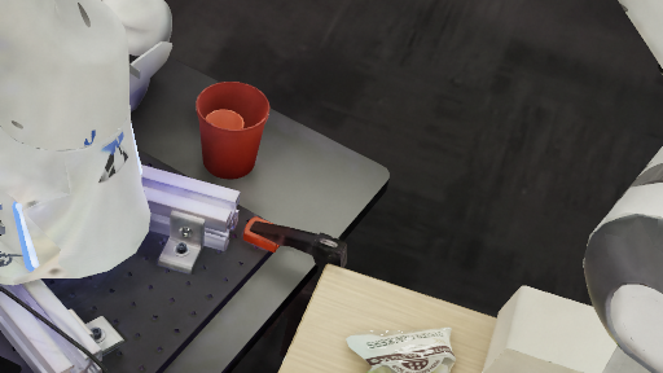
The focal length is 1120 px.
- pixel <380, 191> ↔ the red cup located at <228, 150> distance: 0.17 m
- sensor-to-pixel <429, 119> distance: 2.36 m
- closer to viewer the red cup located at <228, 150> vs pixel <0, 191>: Pixel <0, 191>
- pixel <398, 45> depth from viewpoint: 2.52 m
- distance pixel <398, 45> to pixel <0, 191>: 1.67 m
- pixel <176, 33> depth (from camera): 2.47 m
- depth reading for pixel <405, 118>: 2.35 m
